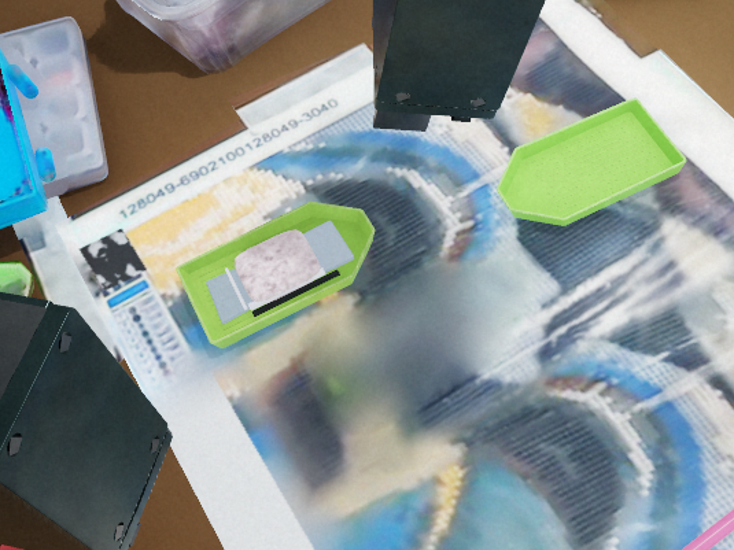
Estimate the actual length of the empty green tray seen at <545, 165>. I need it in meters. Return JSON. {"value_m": 0.089}
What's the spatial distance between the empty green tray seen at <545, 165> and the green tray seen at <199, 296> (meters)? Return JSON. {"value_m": 0.181}
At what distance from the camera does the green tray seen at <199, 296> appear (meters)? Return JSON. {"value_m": 0.459}
